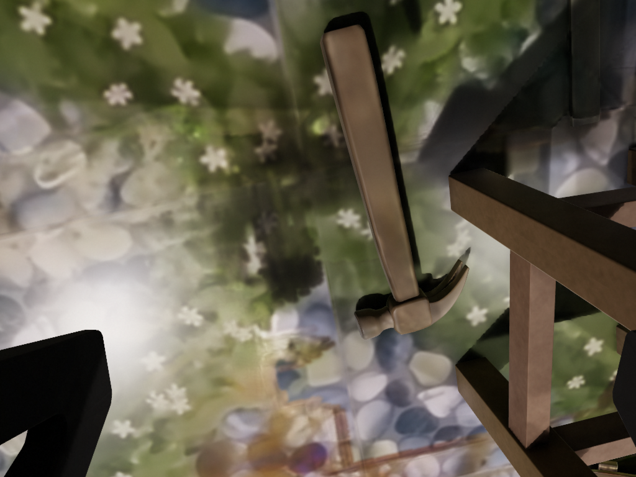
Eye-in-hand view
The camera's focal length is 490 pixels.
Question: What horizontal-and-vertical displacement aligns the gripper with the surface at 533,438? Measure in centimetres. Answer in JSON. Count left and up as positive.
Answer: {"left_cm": -16.7, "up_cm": -23.8}

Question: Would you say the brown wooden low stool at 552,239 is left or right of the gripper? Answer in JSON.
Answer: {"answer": "right"}

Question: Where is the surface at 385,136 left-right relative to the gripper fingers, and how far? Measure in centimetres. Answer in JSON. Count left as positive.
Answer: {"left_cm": -5.0}

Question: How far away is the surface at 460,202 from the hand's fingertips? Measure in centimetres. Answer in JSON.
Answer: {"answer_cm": 38.8}

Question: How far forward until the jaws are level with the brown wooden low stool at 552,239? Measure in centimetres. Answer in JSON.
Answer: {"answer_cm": 22.0}

